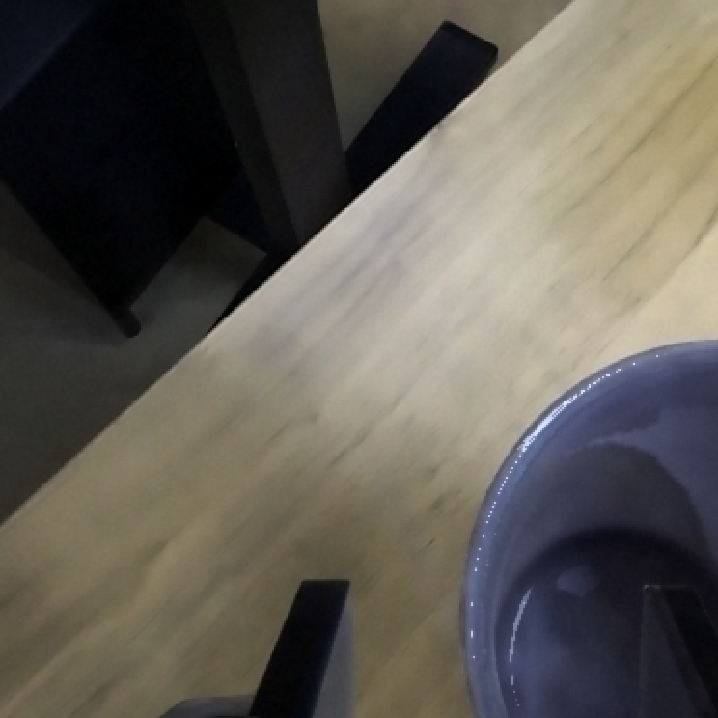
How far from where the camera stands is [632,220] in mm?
308

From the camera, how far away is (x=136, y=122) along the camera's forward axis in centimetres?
80.1

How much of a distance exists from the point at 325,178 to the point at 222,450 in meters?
0.588

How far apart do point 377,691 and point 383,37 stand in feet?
3.182

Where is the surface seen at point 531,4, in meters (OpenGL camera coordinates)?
(0.196, 0.405, -1.138)

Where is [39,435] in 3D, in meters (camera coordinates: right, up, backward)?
(-0.291, -0.066, -1.015)

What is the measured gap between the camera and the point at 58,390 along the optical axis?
3.373 feet

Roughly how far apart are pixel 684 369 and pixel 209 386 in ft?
0.542

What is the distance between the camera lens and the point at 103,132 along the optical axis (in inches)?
30.35

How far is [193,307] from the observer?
1.046 m

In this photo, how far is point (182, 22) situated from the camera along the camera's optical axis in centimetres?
77.5

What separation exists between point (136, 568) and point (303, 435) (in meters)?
0.054

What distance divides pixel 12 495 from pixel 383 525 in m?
0.784

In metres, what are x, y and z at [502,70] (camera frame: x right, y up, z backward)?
(0.047, 0.094, -0.328)

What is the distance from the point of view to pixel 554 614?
0.265m

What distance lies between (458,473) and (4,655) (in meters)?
0.121

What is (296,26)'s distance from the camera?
0.658 m

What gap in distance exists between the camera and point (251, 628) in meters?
0.279
